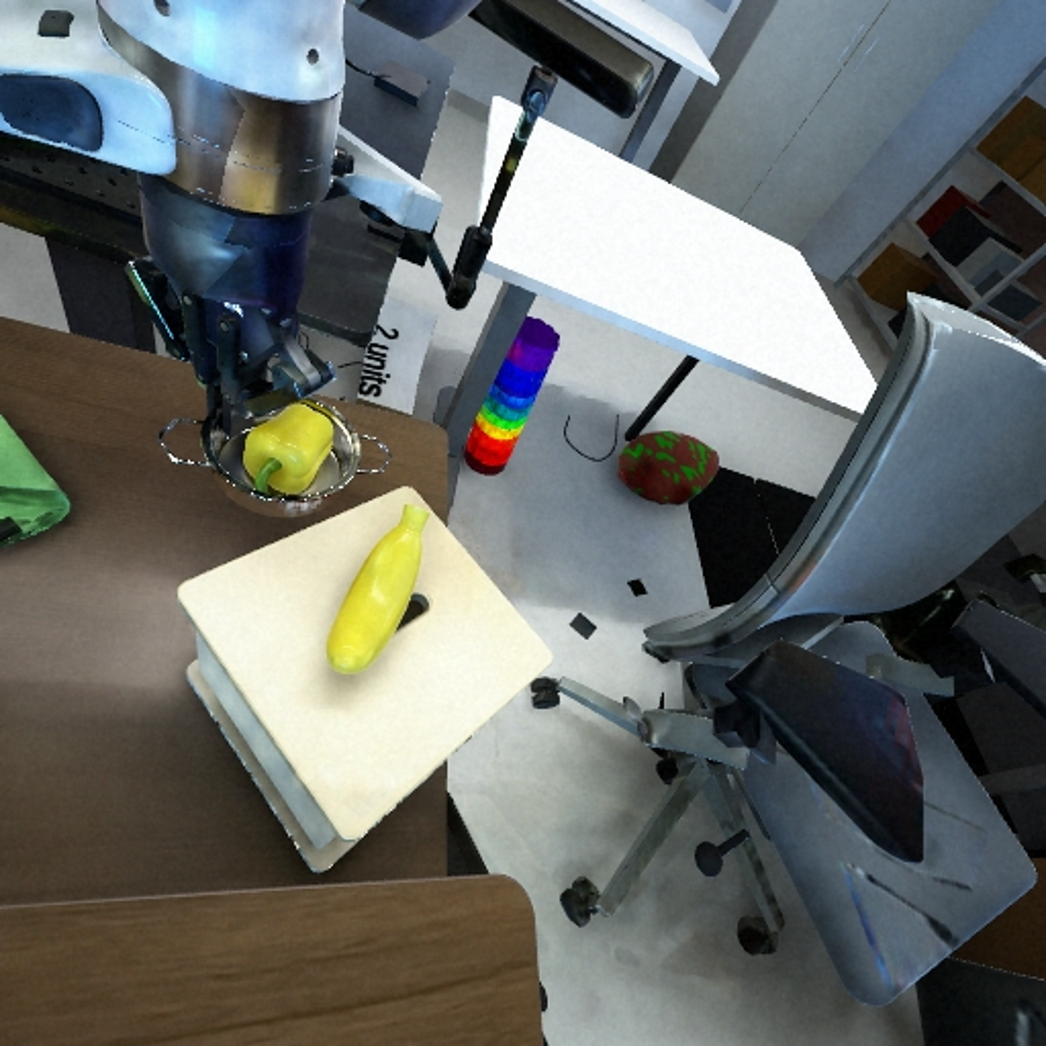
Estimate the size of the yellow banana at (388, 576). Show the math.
Real size ≈ 9.5 cm
Edge pixels: (341, 671), (422, 508)
Size in the image = √((422 - 341)² + (671 - 508)²) = 182 px
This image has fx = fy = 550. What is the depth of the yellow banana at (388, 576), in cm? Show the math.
Depth = focal length · real size / size in the image = 550 · 9.5 / 182 = 28.7 cm
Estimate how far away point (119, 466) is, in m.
0.403
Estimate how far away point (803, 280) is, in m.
1.253
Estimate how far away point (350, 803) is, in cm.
24.5
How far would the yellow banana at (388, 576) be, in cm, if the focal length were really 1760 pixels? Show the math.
Depth = focal length · real size / size in the image = 1760 · 9.5 / 182 = 91.9 cm
